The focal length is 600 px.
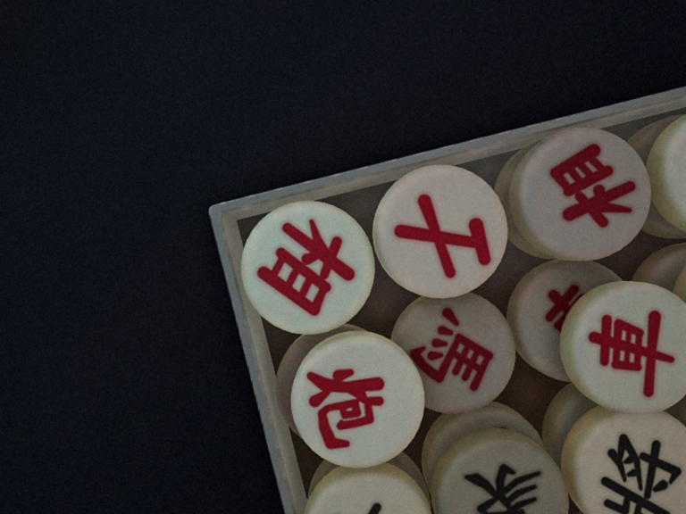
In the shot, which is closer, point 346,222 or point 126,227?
point 346,222

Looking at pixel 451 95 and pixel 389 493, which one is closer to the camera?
pixel 389 493

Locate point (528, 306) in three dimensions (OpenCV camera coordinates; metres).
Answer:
(0.039, 0.010, 0.126)

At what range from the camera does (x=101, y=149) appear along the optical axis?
14.0 centimetres

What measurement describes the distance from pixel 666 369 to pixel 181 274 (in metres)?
0.105

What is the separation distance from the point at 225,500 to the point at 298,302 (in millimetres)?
57

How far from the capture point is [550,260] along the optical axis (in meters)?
0.135

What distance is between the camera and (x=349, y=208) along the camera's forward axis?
13.5cm

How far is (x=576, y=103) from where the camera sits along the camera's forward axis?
14.0cm

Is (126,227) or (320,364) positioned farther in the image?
(126,227)

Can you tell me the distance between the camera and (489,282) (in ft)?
0.444

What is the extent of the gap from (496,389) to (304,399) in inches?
1.62

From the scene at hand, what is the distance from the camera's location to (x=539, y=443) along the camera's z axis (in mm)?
126

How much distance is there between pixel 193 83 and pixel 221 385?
0.071 metres

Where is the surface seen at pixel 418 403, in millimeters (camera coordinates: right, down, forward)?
(15, 29, 117)

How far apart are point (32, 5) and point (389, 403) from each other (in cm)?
12.2

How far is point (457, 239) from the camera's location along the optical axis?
11.7cm

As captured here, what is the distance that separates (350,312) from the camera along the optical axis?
0.117 meters

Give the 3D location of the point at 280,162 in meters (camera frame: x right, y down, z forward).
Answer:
(-0.015, -0.022, 0.140)

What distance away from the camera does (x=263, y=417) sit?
4.61 inches
